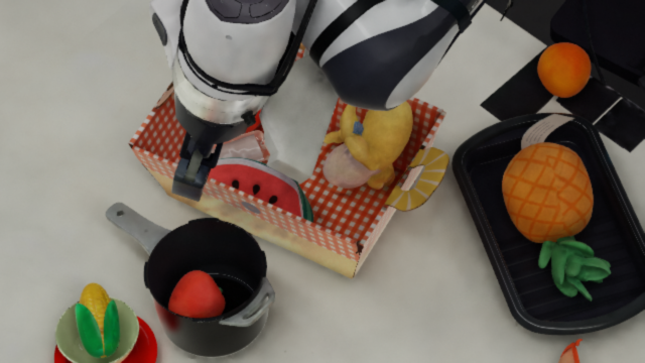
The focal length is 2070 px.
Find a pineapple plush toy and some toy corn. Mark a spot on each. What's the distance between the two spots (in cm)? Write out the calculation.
Pineapple plush toy: at (551, 204), depth ≈ 201.6 cm
Toy corn: at (105, 315), depth ≈ 198.3 cm
Offset in the image plane ≈ 44.3 cm
Depth offset = 201.6 − 198.3 = 3.3 cm
Distance = √(offset in the image plane² + depth offset²) = √(44.3² + 3.3²) = 44.4 cm
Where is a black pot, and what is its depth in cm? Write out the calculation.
Pixel: (241, 290)
Edges: (149, 291), (253, 238)
Size in pixels = √((253 − 149)² + (291 − 238)²) = 117 px
Real size ≈ 11.3 cm
Depth = focal length × real size / size in pixels = 2070 × 11.3 / 117 = 199.9 cm
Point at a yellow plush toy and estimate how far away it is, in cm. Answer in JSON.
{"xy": [350, 161], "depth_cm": 204.5}
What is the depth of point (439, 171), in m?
1.987
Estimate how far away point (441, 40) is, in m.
1.694
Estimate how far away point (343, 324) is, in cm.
203.1
